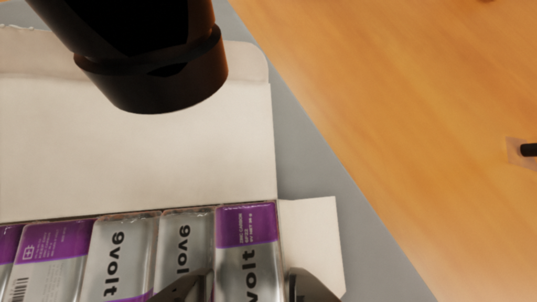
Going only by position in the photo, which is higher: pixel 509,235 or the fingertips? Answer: pixel 509,235
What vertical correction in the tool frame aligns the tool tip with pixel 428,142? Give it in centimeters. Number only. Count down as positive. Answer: -5.3
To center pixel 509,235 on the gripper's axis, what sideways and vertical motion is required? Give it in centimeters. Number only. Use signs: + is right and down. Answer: (+17.3, +1.3)
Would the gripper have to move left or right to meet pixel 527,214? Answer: right
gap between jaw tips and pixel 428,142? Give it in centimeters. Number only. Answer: 15.6
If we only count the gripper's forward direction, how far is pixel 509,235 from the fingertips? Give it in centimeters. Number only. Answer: 5.9
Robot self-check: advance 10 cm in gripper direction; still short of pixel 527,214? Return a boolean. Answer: false
